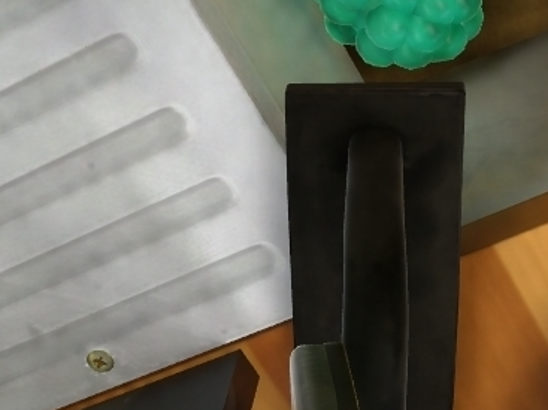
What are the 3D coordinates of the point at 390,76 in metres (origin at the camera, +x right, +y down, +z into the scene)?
(0.033, -0.036, 0.328)

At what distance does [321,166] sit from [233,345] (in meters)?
0.06

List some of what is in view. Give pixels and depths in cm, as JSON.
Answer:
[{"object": "green toy", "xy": [403, 15], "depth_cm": 28.8}]

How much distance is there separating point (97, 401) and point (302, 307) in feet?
0.20

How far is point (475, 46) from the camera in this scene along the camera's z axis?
31.7 cm

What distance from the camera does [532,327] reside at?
252 mm

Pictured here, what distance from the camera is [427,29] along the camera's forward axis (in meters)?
0.29

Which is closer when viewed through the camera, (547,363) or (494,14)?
(547,363)

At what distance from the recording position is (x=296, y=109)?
22.3 cm

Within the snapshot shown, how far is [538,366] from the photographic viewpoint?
0.26 m

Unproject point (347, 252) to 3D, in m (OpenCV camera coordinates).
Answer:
(0.012, 0.008, 0.197)

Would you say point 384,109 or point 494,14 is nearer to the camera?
point 384,109

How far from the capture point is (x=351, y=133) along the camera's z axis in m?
0.23

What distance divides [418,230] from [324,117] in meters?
0.03

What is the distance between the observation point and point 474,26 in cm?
29.4

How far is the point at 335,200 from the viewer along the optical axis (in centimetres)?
23.4
